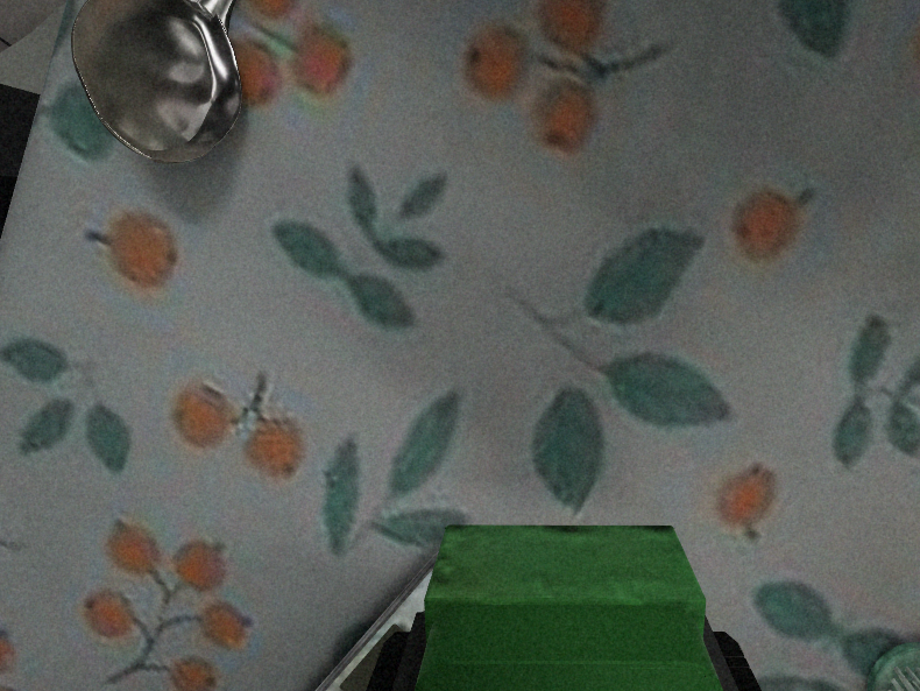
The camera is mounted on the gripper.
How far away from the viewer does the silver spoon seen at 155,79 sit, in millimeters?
204 mm.

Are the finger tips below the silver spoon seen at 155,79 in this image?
Yes.

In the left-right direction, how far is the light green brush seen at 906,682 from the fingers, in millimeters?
Right 137 mm.

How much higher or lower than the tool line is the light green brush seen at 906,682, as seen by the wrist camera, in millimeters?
Down 62 mm.

